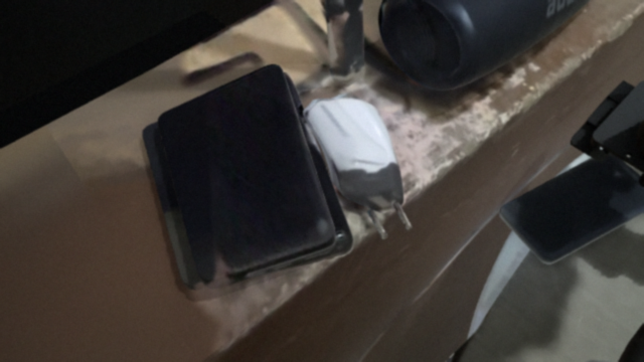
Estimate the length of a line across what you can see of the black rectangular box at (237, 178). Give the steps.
Physical span ~ 9.1 cm
Opposite edges: (177, 198), (310, 154)
Apparent span = sqrt((310 - 177)**2 + (198 - 154)**2) = 140 px
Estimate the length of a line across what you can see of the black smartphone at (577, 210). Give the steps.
Physical span ~ 7.4 cm
Opposite edges: (558, 175), (594, 240)
Apparent span = sqrt((594 - 558)**2 + (240 - 175)**2) = 74 px
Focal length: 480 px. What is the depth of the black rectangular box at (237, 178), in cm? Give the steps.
Depth = focal length * physical span / apparent span = 480 * 9.1 / 140 = 31.2 cm
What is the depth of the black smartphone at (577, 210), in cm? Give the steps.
Depth = focal length * physical span / apparent span = 480 * 7.4 / 74 = 48.0 cm
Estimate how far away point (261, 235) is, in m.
0.284
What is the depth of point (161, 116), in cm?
35.1
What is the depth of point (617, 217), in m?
0.444
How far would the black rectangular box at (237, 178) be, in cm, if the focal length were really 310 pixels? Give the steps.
Depth = focal length * physical span / apparent span = 310 * 9.1 / 140 = 20.1 cm
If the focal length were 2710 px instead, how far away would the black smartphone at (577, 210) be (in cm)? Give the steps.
Depth = focal length * physical span / apparent span = 2710 * 7.4 / 74 = 271.0 cm
